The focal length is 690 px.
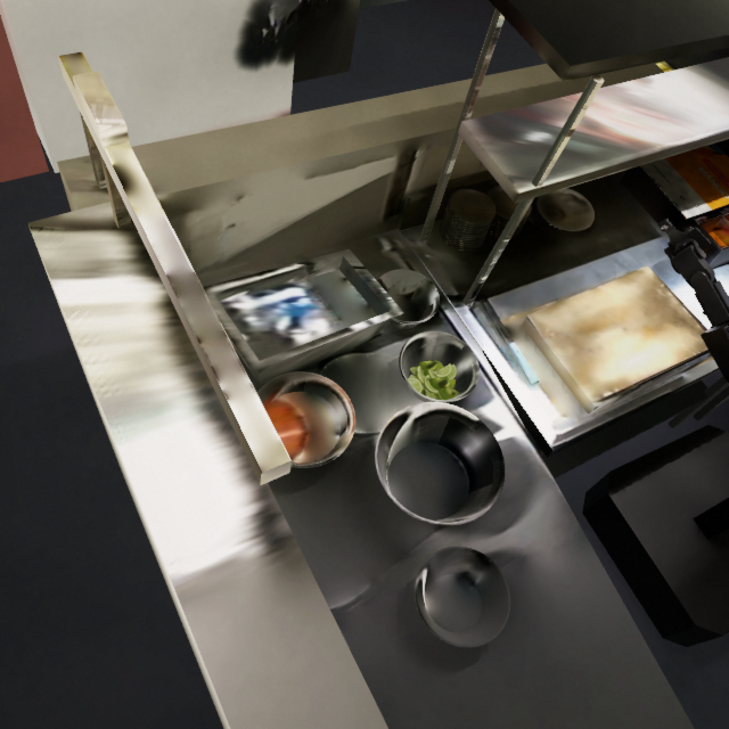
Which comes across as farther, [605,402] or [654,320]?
[654,320]

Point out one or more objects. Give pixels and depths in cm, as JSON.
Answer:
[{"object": "cream cutting board", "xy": [619, 332], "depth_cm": 185.8}, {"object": "large steel bowl", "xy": [466, 468], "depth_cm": 162.1}, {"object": "small dish", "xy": [573, 209], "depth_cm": 213.5}]

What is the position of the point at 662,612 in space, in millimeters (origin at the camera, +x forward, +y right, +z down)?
(2327, 1000, 832)

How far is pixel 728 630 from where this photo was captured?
2.203 metres

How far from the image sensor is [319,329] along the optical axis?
5.516 feet

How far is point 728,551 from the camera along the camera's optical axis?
2.346m

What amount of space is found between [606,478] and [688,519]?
0.298 metres

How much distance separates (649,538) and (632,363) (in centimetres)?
82.4

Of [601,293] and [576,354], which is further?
[601,293]

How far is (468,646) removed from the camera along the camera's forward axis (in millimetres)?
1350

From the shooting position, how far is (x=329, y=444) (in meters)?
1.557

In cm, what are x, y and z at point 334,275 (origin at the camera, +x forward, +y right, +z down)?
(177.6, -7.7, -22.9)

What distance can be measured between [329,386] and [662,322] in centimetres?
95.9

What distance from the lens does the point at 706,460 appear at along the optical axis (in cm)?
252.2

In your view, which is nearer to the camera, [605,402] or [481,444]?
[481,444]

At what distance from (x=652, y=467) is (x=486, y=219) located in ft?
3.884

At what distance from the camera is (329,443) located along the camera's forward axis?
1.559m

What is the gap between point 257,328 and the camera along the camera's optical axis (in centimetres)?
165.6
